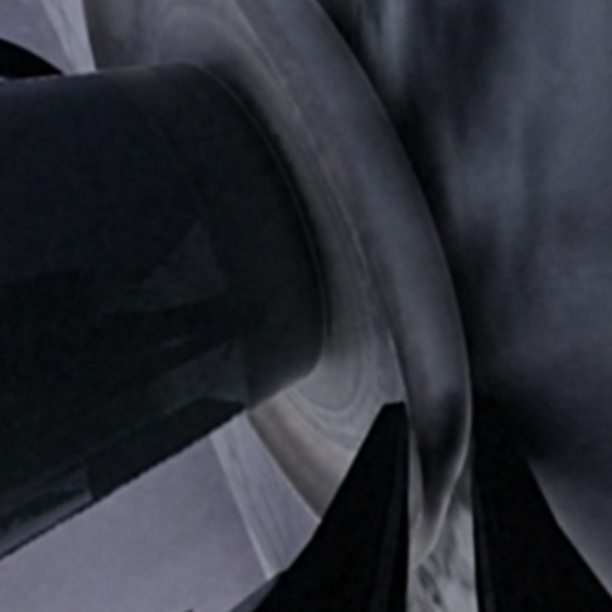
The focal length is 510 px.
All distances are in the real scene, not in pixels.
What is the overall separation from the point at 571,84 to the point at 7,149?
0.297 ft

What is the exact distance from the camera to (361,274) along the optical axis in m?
0.10

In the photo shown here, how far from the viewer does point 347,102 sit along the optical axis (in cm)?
7.5

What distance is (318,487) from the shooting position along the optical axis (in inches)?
7.57

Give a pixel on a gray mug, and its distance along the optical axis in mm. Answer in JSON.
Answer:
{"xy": [150, 206], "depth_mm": 100}

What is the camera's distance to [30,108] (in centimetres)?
10.4

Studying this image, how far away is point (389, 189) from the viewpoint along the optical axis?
0.08 m

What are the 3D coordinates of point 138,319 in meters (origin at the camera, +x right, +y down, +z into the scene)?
(-0.026, 0.001, 0.100)

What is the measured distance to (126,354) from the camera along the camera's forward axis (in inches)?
3.97

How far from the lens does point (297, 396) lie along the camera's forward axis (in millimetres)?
188

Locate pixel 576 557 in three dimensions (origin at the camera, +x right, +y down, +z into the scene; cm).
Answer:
(3.1, 2.8, 5.5)

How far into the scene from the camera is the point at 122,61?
0.18m
